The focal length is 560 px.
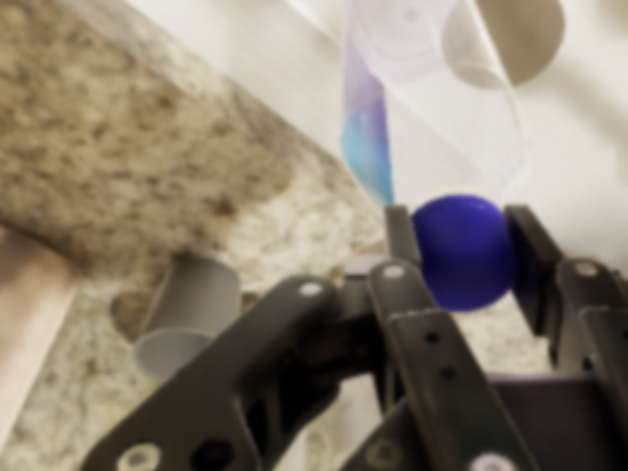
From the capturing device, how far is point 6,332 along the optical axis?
0.319m

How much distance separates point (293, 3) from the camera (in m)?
0.447

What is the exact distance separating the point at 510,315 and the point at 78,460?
0.936ft

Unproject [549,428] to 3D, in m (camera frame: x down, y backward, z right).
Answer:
(0.029, -0.085, 0.036)

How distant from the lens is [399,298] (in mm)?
113

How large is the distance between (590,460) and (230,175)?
257 mm

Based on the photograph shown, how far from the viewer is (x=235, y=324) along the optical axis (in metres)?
0.110

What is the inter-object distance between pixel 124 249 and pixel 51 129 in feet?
0.298

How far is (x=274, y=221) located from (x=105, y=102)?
0.113 m

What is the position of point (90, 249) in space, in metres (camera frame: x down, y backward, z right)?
(0.005, -0.361, -0.133)

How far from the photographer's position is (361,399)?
313mm

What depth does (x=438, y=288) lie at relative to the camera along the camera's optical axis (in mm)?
153

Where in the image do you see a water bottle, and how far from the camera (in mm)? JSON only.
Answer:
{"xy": [414, 88], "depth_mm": 169}

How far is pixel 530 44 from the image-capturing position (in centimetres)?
46.5

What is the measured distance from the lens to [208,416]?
90mm
